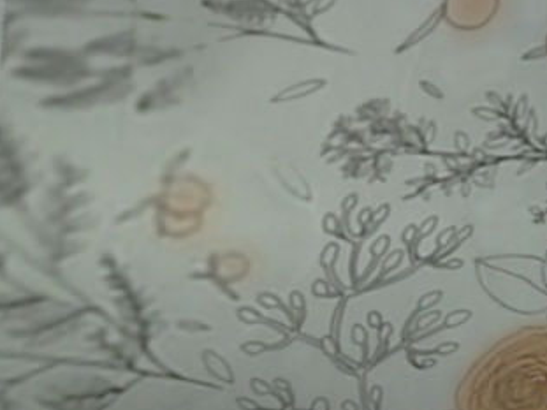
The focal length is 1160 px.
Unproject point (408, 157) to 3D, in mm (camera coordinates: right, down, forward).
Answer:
(28, -10, 239)

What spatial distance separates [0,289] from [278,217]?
0.189 feet

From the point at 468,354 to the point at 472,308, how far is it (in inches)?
0.52

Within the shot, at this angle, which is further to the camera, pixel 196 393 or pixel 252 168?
pixel 196 393

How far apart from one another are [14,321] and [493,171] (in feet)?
0.342

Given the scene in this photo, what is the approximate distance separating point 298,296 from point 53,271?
0.053m

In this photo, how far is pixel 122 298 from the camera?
0.236m

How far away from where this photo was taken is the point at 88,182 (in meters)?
0.221

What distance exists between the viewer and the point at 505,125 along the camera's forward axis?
0.242m

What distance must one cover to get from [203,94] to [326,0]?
1.12 inches

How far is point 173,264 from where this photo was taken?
0.236 m

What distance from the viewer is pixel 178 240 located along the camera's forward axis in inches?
9.18

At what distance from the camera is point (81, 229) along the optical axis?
0.226 meters

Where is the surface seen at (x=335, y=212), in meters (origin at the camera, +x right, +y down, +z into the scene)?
(0.013, 0.001, 0.241)

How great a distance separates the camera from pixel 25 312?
0.231 m

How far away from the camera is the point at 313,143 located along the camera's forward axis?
231 mm

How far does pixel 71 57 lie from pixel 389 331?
0.325ft

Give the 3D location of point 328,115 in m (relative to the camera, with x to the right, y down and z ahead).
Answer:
(0.011, -0.018, 0.229)

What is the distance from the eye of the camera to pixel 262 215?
0.774 ft
